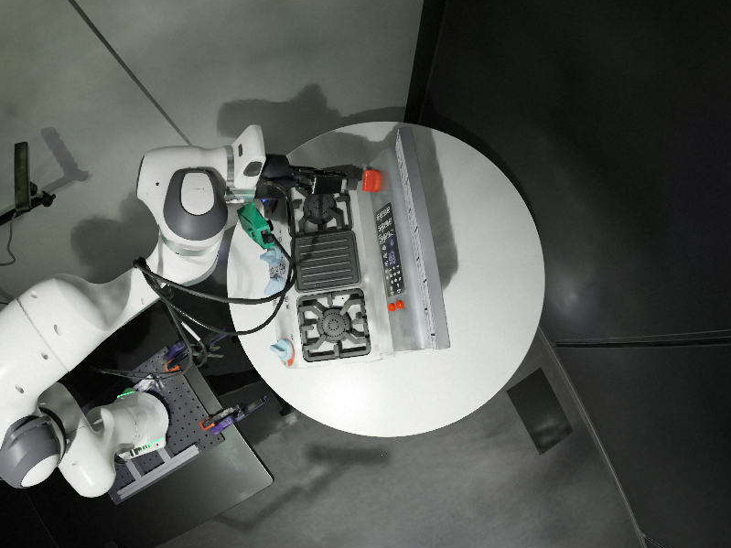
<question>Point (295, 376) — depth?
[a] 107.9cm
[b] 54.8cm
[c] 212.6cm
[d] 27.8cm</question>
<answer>a</answer>
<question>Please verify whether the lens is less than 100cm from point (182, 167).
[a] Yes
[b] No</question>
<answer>a</answer>
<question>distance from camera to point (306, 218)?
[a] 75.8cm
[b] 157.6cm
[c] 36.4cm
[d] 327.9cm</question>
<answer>a</answer>
